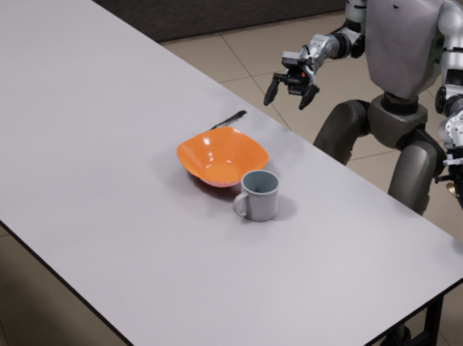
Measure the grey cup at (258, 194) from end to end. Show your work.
Actual size ≈ 11.7 cm
Endpoints: (250, 220), (267, 170)
Size in pixels = √((267 - 250)² + (220 - 170)²) = 53 px
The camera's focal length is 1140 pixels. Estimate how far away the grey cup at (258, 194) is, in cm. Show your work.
Depth = focal length × actual size / size in pixels = 1140 × 11.7 / 53 = 251.7 cm
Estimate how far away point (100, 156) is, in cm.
270.2
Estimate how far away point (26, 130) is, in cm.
278.3
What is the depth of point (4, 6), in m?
3.26
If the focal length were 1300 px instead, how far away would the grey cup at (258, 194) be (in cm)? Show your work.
Depth = focal length × actual size / size in pixels = 1300 × 11.7 / 53 = 287.0 cm
